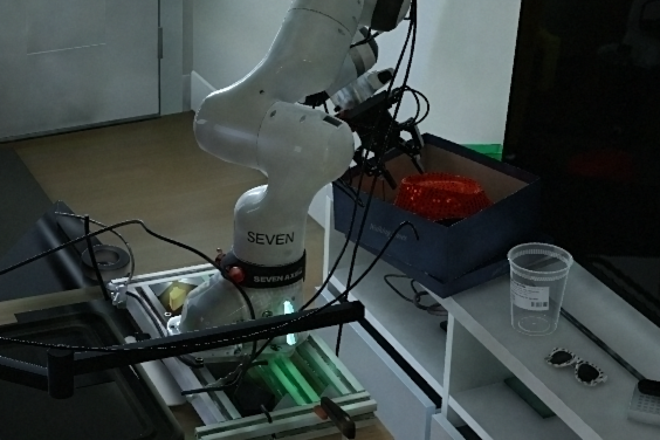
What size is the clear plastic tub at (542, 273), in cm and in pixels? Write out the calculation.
Physical size ≈ 16.7 cm
Edges: (540, 243), (540, 335)
Size in the image = 335 − 243 = 92 px
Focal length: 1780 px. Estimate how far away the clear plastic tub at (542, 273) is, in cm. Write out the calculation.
Depth = focal length × physical size ÷ size in the image = 1780 × 16.7 ÷ 92 = 323.1 cm
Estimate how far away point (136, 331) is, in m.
2.882
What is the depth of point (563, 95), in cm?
333.8
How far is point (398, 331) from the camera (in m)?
3.569
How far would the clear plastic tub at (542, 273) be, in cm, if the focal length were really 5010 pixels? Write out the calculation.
Depth = focal length × physical size ÷ size in the image = 5010 × 16.7 ÷ 92 = 909.4 cm
